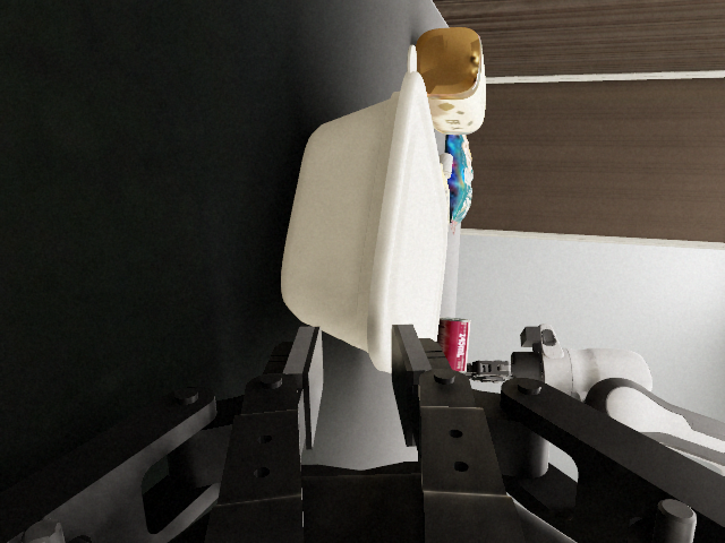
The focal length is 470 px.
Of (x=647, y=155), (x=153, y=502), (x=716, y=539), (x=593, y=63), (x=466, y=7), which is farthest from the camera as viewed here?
(x=647, y=155)

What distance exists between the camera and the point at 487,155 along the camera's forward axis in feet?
5.33

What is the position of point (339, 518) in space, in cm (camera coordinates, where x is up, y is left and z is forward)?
(-3.8, 0.4, 7.2)

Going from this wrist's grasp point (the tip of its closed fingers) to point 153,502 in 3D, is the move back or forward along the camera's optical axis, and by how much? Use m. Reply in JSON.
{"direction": "back", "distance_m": 0.050}

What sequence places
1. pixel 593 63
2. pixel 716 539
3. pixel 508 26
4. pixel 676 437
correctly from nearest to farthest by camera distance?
pixel 716 539
pixel 676 437
pixel 508 26
pixel 593 63

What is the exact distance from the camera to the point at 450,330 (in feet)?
2.55

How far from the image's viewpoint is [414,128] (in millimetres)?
199

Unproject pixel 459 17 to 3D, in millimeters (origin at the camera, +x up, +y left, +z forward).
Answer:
(637, -243, 1185)

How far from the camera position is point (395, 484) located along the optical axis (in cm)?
7.9

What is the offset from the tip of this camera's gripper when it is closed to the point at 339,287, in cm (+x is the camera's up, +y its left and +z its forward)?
(2.3, 0.7, 2.5)

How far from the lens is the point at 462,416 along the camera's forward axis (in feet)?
0.29

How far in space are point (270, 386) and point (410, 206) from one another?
0.11 m

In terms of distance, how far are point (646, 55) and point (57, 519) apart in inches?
64.67

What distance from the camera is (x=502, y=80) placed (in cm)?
155.2

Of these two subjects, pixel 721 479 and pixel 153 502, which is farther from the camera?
pixel 153 502

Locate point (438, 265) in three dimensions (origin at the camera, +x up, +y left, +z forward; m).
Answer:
(0.004, -0.051, 0.318)

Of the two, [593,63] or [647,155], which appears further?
[647,155]

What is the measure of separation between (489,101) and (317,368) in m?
1.62

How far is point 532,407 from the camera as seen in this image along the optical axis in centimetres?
10.0

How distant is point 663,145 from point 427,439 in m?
1.73

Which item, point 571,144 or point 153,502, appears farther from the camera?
point 571,144

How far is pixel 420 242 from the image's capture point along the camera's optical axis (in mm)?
236

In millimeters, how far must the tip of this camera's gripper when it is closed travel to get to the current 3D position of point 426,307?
130

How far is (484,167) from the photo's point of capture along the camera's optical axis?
5.374 feet

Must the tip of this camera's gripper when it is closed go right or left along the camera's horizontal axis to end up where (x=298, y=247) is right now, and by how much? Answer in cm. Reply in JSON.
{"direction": "left", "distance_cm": 2.4}

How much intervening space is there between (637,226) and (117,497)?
1.75 m

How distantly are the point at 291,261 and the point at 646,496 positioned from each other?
5.56 inches
